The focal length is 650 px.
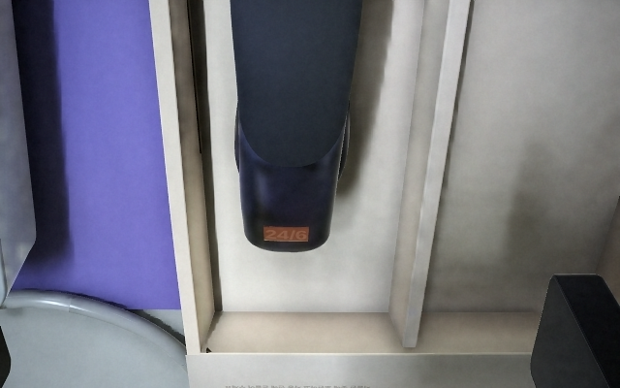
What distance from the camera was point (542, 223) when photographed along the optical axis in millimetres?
271

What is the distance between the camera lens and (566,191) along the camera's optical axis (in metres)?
0.26

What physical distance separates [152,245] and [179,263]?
1.41 inches

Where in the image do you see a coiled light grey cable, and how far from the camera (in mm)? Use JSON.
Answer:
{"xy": [85, 309], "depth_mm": 288}

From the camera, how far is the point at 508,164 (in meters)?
0.26

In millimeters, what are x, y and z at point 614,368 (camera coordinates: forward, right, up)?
(81, 38, -22)

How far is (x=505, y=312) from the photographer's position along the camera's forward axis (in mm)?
298

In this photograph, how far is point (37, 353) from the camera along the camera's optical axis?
0.32m

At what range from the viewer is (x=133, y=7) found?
0.734ft

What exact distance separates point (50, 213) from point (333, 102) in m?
0.15

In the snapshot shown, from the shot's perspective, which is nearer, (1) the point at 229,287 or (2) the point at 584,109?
(2) the point at 584,109

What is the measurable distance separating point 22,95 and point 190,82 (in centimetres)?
6.6

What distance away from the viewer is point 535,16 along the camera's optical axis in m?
0.22

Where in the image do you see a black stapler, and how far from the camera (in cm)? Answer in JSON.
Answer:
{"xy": [281, 172], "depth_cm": 19.0}

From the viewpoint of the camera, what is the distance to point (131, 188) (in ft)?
0.86

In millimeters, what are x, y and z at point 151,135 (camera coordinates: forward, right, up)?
(251, -61, 22)

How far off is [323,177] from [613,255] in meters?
0.15

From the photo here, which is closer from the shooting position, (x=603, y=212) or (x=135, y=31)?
(x=135, y=31)
